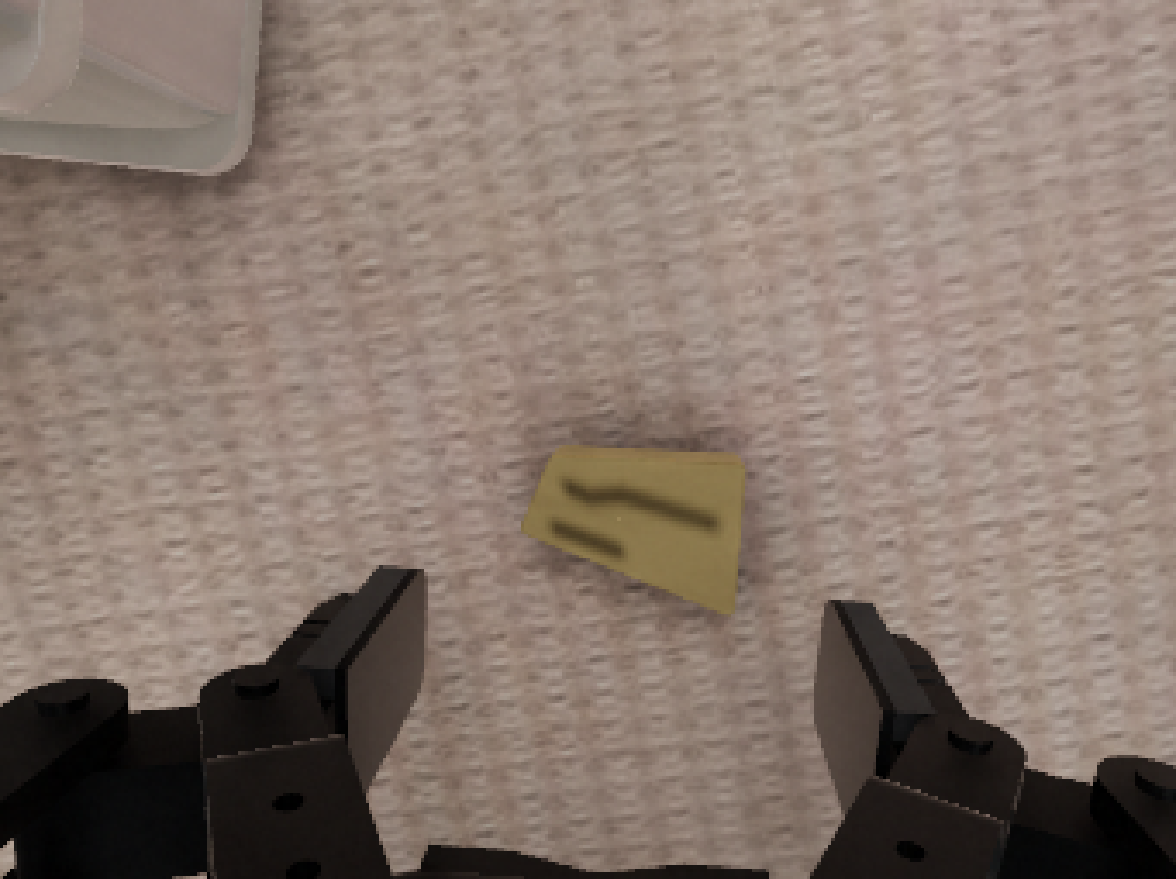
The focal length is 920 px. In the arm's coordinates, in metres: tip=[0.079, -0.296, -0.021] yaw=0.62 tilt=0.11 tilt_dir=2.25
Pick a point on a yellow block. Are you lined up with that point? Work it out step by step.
Yellow block: pixel (612, 518)
Going straight down, the gripper lands at: (629, 569)
Offset right in the picture ≈ -0.005 m
Offset up in the picture ≈ 0.011 m
Picture right, in the arm's axes = (cos(yaw), sin(yaw)) = (cos(0.62), sin(0.62)) = (0.814, 0.581)
Picture up, in the arm's axes = (-sin(yaw), cos(yaw)) = (-0.581, 0.814)
Move = offset right * picture right + offset up * picture up = -0.005 * (0.814, 0.581) + 0.011 * (-0.581, 0.814) = (-0.010, 0.006) m
New position = tip + move = (0.079, -0.296) + (-0.010, 0.006) = (0.069, -0.290) m
Length of the move = sqrt((-0.010)^2 + 0.006^2) = 0.012 m
Lined up (within 0.02 m)? 0.012 < 0.02, so yes
